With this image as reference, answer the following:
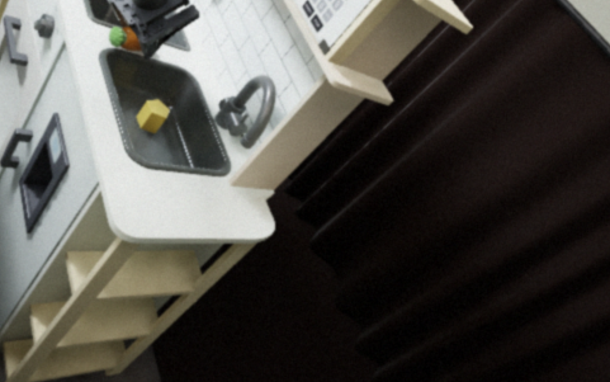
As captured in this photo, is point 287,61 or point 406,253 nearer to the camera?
point 287,61

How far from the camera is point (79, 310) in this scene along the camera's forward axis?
2.491ft

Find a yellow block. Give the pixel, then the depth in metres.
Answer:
(149, 112), 0.820 metres

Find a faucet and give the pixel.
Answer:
[268, 99]

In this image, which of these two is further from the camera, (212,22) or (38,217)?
(212,22)

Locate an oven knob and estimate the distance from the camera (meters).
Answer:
(45, 29), 0.837 meters

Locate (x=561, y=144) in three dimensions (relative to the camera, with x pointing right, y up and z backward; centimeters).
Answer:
(60.9, 11.2, -121.8)

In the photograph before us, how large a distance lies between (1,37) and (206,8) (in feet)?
1.424

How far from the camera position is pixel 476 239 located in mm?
1392

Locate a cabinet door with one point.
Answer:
(60, 151)

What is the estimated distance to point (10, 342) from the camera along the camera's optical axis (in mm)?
942

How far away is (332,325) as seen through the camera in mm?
1587

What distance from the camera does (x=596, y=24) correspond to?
166.3cm

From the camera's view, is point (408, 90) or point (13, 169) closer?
point (13, 169)

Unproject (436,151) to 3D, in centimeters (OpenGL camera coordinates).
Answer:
(37.3, 11.1, -144.8)

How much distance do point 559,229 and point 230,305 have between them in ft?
2.782

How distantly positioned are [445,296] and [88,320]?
0.907 metres

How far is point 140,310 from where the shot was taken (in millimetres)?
977

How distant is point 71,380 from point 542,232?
3.569ft

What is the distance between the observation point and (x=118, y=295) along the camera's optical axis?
0.776 meters

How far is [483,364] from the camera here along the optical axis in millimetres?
1308
